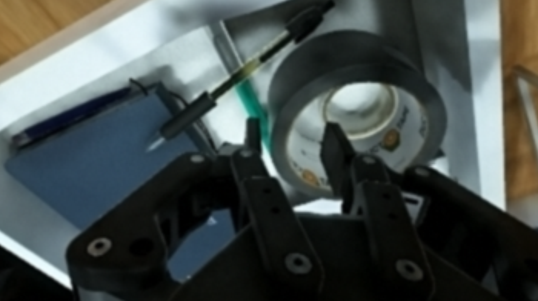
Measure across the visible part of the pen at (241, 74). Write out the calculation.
Actual span ≈ 14.2 cm
Edge pixels: (145, 151), (333, 1)
Apparent span = sqrt((333 - 145)^2 + (151 - 1)^2) = 241 px
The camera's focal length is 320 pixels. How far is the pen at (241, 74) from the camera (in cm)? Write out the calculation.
Depth = focal length * actual span / apparent span = 320 * 14.2 / 241 = 18.9 cm
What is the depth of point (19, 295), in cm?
100.7
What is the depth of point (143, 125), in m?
0.205
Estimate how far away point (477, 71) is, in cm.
14.8
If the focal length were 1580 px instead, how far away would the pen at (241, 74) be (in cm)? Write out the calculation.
Depth = focal length * actual span / apparent span = 1580 * 14.2 / 241 = 93.1 cm
